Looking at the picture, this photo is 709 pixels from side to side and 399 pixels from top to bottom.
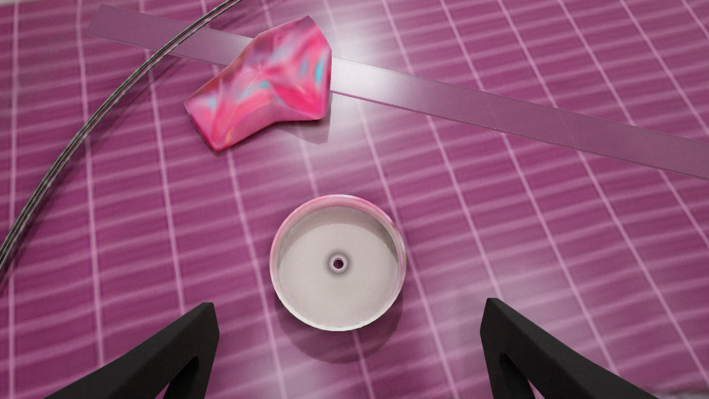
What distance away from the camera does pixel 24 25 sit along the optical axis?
0.638 feet

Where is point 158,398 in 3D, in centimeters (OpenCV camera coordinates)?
(-7.2, 7.3, 14.0)

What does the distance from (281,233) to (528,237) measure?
106mm

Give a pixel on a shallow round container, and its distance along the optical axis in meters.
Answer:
[357,237], 0.157 meters

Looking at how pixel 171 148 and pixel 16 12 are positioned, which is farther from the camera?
pixel 16 12

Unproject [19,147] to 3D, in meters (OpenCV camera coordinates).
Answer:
(-0.151, -0.023, 0.170)

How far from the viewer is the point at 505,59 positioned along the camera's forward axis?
0.640ft

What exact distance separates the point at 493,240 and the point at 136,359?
0.448 ft

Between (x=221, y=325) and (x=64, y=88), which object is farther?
(x=64, y=88)

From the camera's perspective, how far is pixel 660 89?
185 mm

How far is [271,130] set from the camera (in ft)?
0.581

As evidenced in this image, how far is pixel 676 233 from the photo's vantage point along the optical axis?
16.3 centimetres

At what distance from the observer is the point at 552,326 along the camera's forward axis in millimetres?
153

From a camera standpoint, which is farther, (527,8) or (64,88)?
(527,8)

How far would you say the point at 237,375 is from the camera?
143 millimetres

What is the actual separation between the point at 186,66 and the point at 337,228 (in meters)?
0.113

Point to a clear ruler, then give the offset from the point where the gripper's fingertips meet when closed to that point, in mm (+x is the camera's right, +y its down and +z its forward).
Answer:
[664, 146], offset (142, -59, 58)

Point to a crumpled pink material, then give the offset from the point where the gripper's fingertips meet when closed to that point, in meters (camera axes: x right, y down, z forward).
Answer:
(295, 66), offset (-0.025, -0.095, 0.058)

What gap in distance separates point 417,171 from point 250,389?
0.368ft

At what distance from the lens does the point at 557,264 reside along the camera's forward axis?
0.161 m
